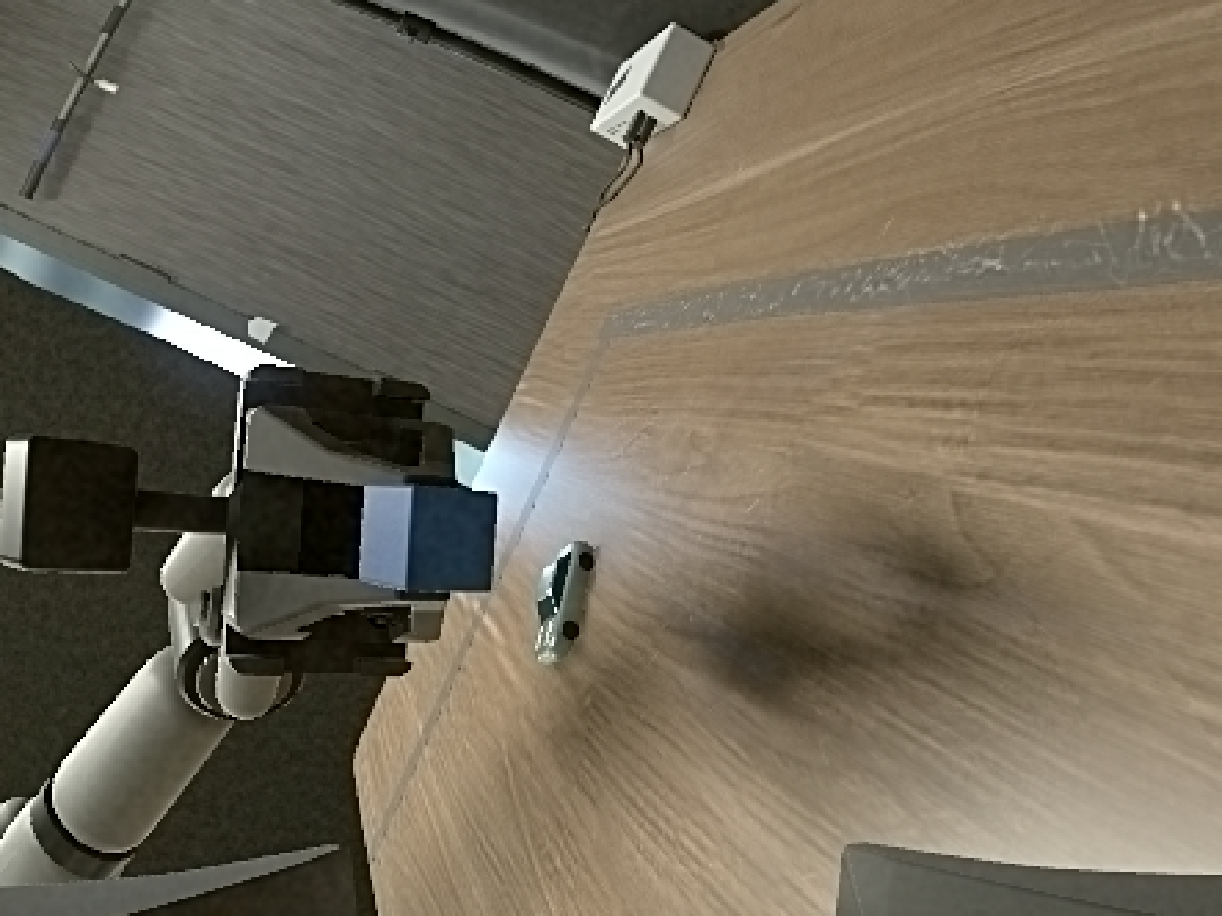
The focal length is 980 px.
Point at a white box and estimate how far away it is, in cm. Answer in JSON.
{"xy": [663, 73], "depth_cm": 75.1}
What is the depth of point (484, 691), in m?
0.63
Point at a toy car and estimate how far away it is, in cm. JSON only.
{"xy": [569, 566], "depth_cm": 53.7}
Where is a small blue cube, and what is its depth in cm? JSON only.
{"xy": [437, 528], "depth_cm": 23.2}
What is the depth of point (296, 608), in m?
0.26
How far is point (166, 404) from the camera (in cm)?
189.9
